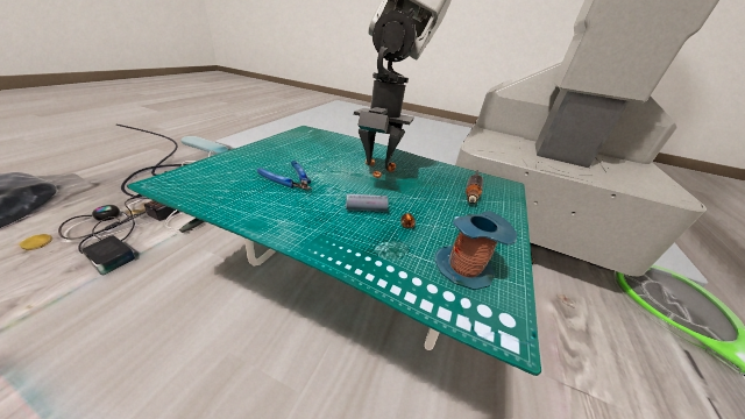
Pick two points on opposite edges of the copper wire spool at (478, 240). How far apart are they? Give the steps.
Physical size ≈ 10.2 cm
Edges: (454, 283), (494, 213)
Size in pixels = √((494 − 454)² + (283 − 213)²) = 81 px
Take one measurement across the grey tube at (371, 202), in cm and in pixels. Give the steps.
Physical size ≈ 6.6 cm
Edges: (346, 201), (387, 203)
Size in pixels = √((387 − 346)² + (203 − 201)²) = 41 px
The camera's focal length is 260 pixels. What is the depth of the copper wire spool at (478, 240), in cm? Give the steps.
Depth = focal length × physical size / size in pixels = 260 × 10.2 / 81 = 32.7 cm
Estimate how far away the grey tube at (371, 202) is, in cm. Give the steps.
Depth = focal length × physical size / size in pixels = 260 × 6.6 / 41 = 41.9 cm
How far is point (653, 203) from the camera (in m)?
0.534
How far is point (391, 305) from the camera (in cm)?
28.2
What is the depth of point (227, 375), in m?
0.441
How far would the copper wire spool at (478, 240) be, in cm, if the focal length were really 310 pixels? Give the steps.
Depth = focal length × physical size / size in pixels = 310 × 10.2 / 81 = 39.0 cm
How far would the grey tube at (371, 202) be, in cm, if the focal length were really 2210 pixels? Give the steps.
Depth = focal length × physical size / size in pixels = 2210 × 6.6 / 41 = 355.8 cm
